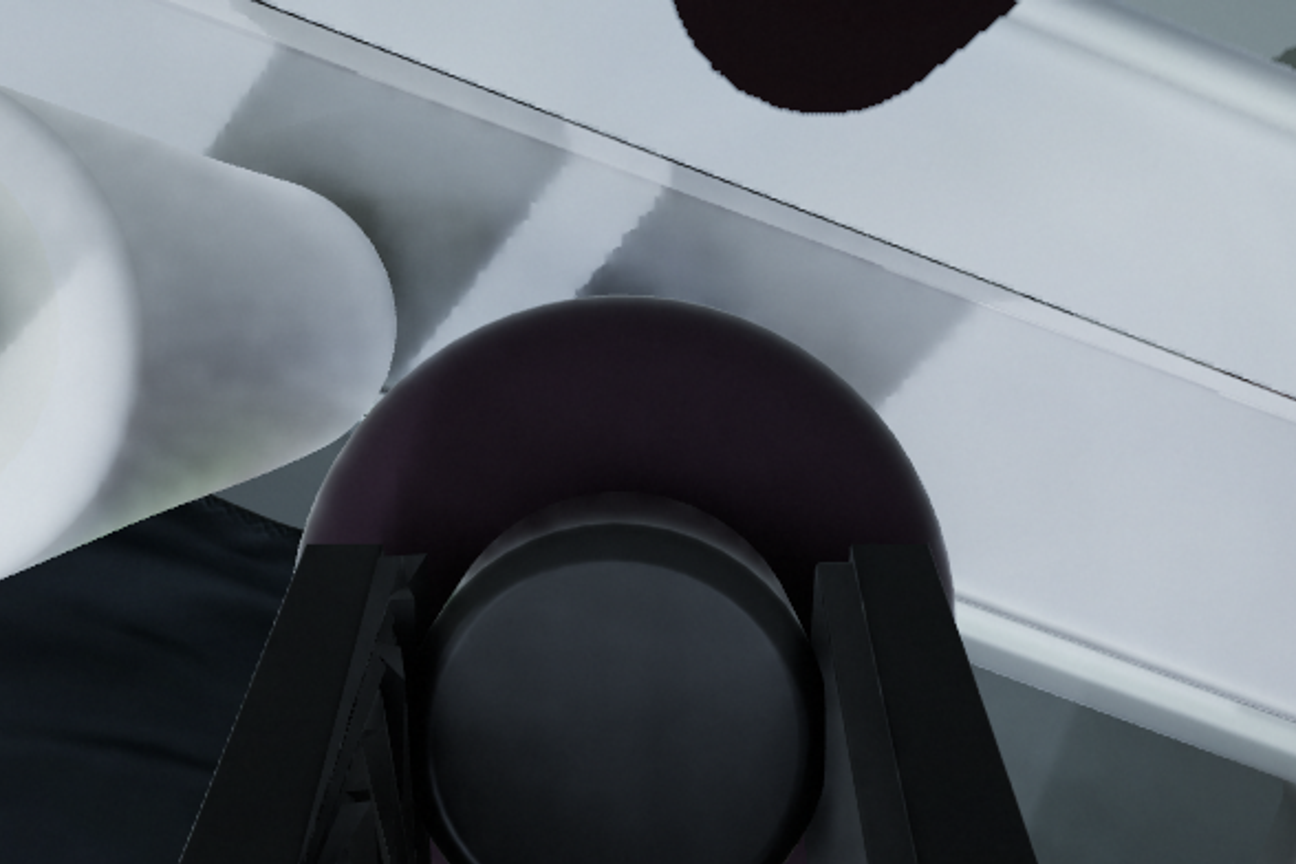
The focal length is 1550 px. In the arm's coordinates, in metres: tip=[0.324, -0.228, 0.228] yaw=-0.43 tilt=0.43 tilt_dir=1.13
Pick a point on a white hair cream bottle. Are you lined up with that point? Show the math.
White hair cream bottle: pixel (62, 219)
Going straight down, the gripper lands at: (628, 453)
Offset right in the image ≈ -0.064 m
Offset up in the image ≈ 0.043 m
Image right, in the arm's axes = (cos(yaw), sin(yaw)) = (cos(-0.43), sin(-0.43)) = (0.909, -0.417)
Image up, in the arm's axes = (-sin(yaw), cos(yaw)) = (0.417, 0.909)
Move = offset right * image right + offset up * image up = -0.064 * (0.909, -0.417) + 0.043 * (0.417, 0.909) = (-0.040, 0.066) m
New position = tip + move = (0.324, -0.228) + (-0.040, 0.066) = (0.284, -0.162) m
Length of the move = sqrt((-0.040)^2 + 0.066^2) = 0.077 m
Lined up (within 0.02 m)? 0.077 >= 0.02, so no
